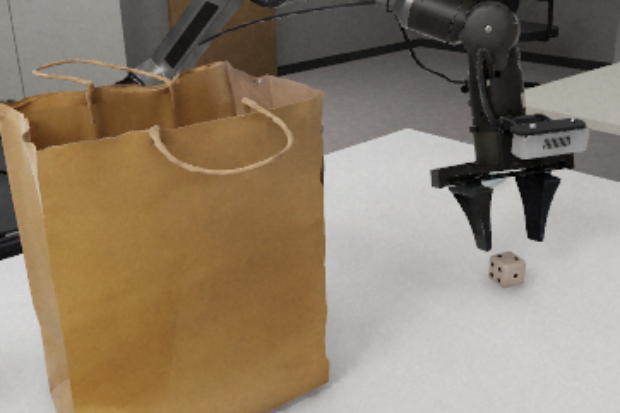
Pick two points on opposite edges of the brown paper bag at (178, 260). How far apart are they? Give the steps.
Physical size ≈ 24.1 cm
Endpoints: (29, 288), (325, 233)
Apparent size = √((325 - 29)² + (288 - 233)²) = 301 px
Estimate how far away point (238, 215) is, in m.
0.470
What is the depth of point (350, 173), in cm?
108.0
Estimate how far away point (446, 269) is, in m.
0.776
